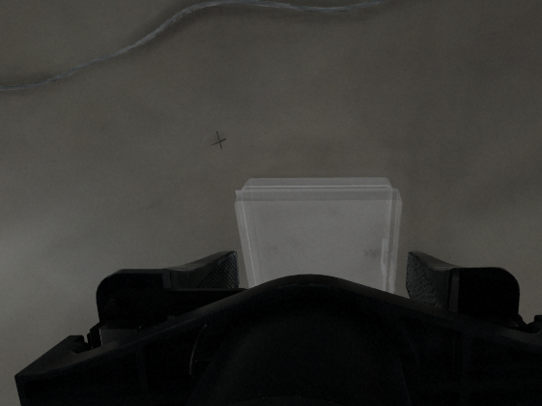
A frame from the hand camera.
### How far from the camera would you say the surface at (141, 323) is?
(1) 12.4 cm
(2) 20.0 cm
1

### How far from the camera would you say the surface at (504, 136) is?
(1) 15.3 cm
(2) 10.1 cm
1

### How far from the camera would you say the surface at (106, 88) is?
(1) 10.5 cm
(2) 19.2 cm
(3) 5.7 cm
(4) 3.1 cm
2

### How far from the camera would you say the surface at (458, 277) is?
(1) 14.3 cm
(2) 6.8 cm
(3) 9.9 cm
3

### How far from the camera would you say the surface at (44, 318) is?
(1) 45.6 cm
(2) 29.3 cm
2

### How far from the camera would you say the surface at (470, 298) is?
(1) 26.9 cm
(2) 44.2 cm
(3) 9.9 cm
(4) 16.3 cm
3

